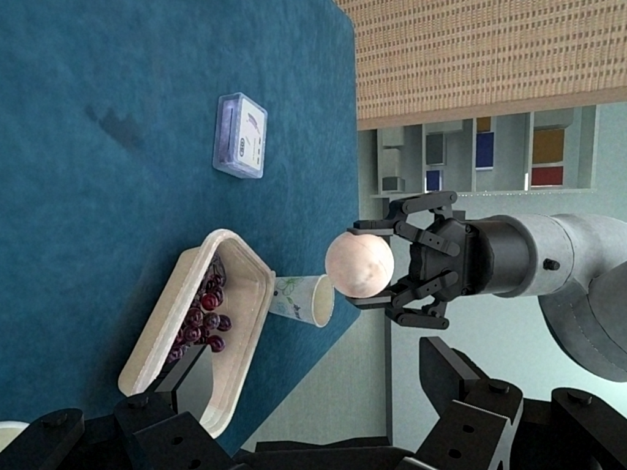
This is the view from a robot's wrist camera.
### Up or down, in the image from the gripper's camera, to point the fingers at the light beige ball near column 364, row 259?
up

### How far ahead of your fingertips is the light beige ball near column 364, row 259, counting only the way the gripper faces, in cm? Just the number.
14.1

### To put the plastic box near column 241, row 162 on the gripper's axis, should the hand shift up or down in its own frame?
up

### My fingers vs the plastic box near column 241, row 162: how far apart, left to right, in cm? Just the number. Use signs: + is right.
-7.8

